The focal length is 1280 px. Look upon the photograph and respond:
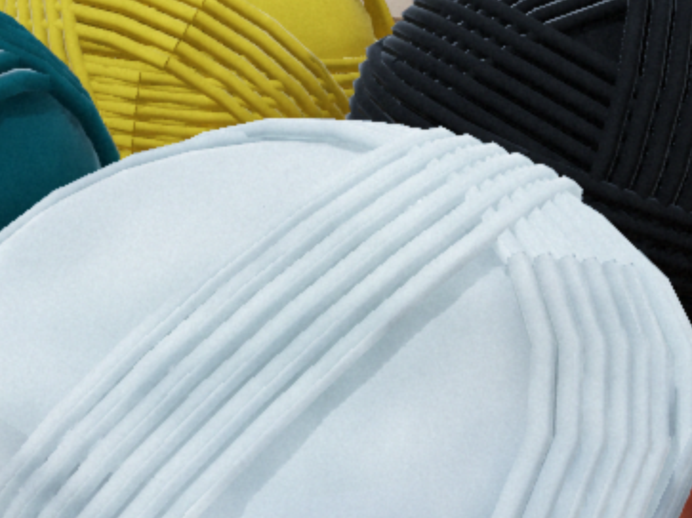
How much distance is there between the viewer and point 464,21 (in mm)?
253

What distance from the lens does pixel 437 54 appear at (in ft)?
0.835

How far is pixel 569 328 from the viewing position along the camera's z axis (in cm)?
12.4

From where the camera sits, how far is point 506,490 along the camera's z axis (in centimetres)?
11.6

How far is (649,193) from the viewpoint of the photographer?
0.231 meters

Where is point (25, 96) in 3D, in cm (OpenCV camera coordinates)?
(-4.9, -2.5, 19.7)

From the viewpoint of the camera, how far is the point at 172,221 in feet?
0.461

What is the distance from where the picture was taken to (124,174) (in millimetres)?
161

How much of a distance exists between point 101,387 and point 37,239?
0.110ft

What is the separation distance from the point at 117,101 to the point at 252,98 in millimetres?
31

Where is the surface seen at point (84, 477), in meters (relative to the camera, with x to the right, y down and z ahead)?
(-0.025, 0.021, 0.119)

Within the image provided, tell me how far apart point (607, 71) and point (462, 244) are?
11.6cm

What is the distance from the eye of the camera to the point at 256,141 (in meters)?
0.167
